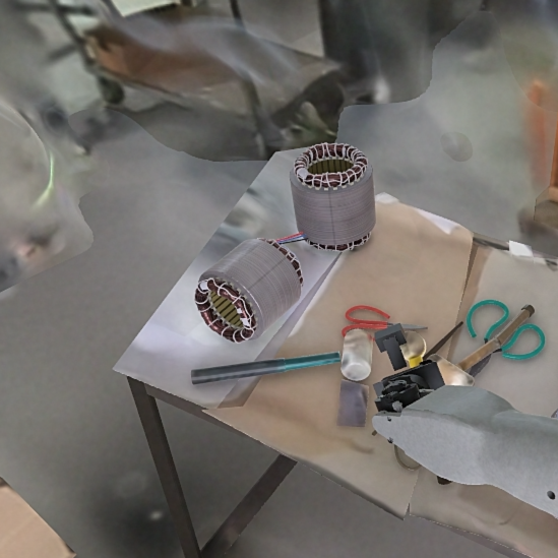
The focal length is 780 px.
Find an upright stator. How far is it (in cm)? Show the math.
Pixel: (332, 219)
Opposite edges: (329, 144), (336, 251)
Size in pixels = √((336 − 329)² + (251 − 144)²) = 107 px
True size ≈ 21.3 cm
Distance from the camera = focal length × true size ÷ size in pixels = 780 × 21.3 ÷ 107 = 155.3 cm
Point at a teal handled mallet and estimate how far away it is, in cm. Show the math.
Pixel: (272, 365)
Opposite edges: (191, 377), (340, 358)
Size in pixels = √((340 − 191)² + (377 − 358)²) = 150 px
True size ≈ 24.8 cm
Distance from the camera = focal length × true size ÷ size in pixels = 780 × 24.8 ÷ 150 = 129.0 cm
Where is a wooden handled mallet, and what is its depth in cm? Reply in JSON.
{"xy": [450, 374], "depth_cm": 127.2}
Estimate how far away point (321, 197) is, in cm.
147.8
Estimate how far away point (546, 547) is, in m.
1.075
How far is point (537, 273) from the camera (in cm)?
152.8
